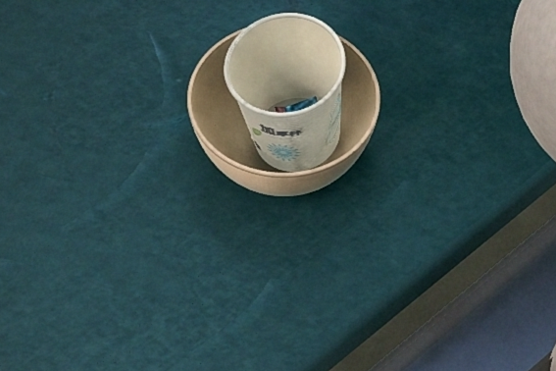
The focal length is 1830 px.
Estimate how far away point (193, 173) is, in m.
1.146
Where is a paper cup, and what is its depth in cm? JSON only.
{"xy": [279, 62], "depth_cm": 113.2}
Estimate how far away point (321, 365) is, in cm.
108.6
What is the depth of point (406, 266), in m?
1.113
